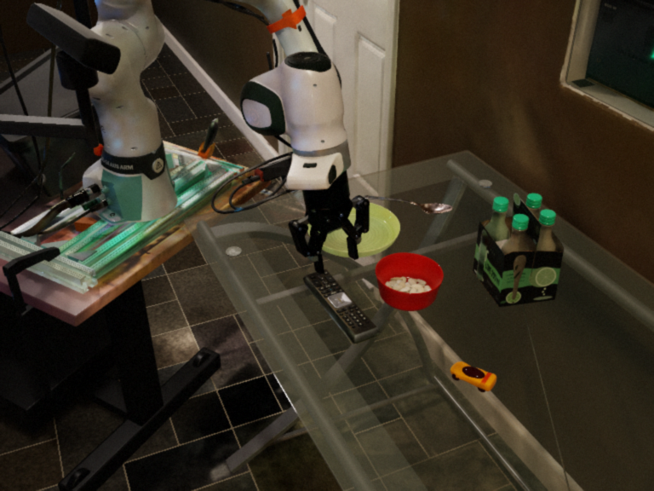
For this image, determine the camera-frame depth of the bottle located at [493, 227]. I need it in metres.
1.26 m.
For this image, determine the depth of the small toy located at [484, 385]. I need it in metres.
1.09 m.
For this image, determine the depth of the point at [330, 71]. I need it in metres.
1.06 m.
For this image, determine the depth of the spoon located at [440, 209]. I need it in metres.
1.52 m.
